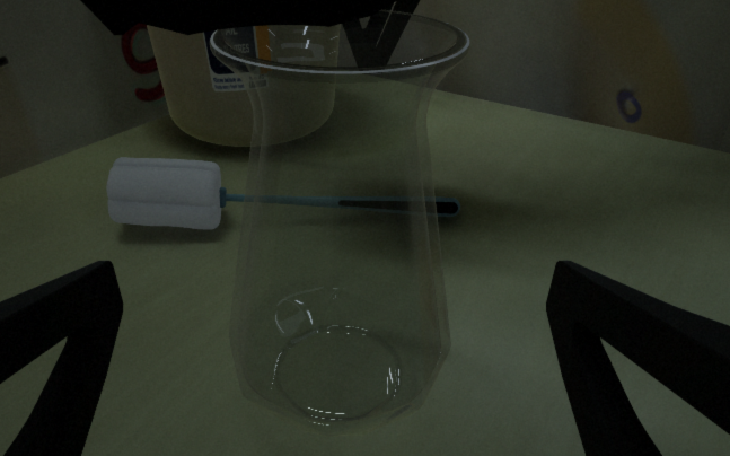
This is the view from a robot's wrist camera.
Q1. What is the distance between the camera and the clear glass vase @ (328, 369)?
A1. 0.22 m

Q2. Who is nearer to the camera, point (33, 331) or the sponge cup brush @ (163, 195)?
A2. Point (33, 331)

Q3. Which is at less depth: point (559, 324) or point (76, 228)?
A3. Point (559, 324)

Q4. Based on this photo, what's the distance between the clear glass vase @ (328, 369) and the sponge cup brush @ (163, 195)?
A4. 0.21 m

Q5. Work out whether point (164, 247) or point (542, 176) is the more distant one.
A5. Point (542, 176)

Q6. Give me the range from the camera to point (31, 201).
A6. 0.44 m

Q7. distance camera point (548, 254)
A7. 0.40 m

Q8. Measure how far point (33, 331) and point (31, 201) are from each other.
A8. 0.40 m

